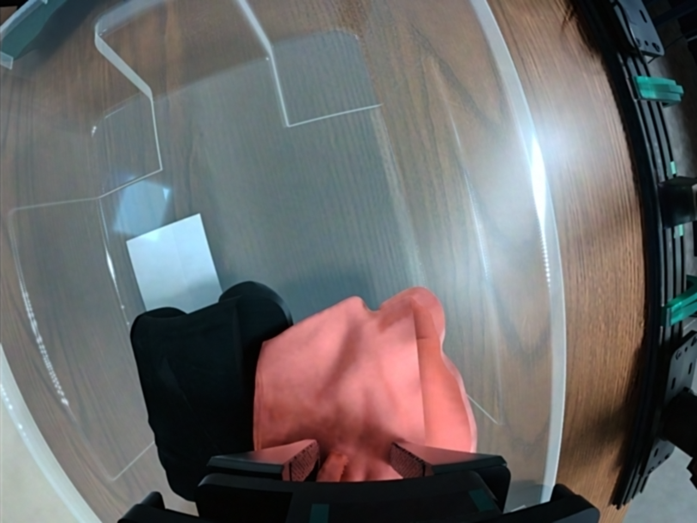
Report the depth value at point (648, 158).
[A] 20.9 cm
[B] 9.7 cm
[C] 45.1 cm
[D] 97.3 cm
[A]
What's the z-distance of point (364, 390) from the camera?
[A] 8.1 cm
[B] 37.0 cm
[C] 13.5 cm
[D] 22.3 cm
[C]
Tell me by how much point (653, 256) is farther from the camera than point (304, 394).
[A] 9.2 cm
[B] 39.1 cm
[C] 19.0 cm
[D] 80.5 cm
[A]
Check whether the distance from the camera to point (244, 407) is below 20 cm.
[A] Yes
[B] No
[A]
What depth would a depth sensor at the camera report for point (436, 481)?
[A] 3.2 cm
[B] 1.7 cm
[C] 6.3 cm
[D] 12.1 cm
[C]
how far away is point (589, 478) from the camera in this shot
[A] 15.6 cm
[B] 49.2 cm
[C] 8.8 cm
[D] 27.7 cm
[D]
